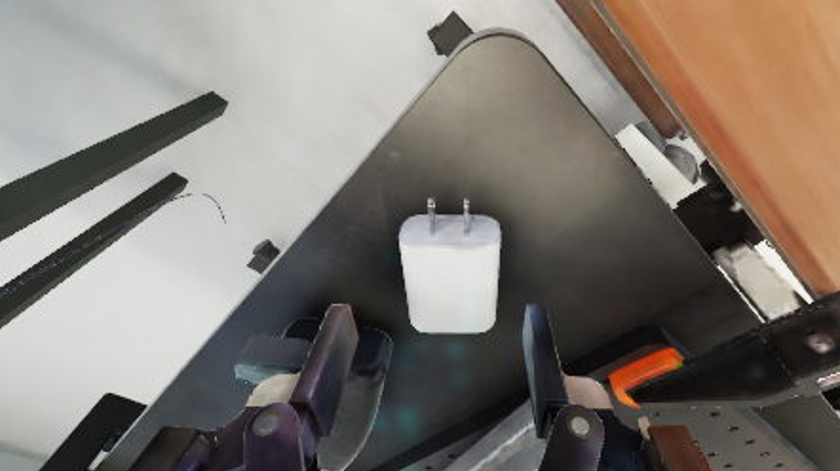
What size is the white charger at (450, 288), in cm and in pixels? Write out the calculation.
Physical span ≈ 5.1 cm
Edge pixels: (450, 215), (450, 332)
Span in the image = 332 - 215 = 117 px
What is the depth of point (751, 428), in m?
0.231
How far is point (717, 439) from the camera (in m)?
0.240
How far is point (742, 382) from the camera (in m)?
0.161
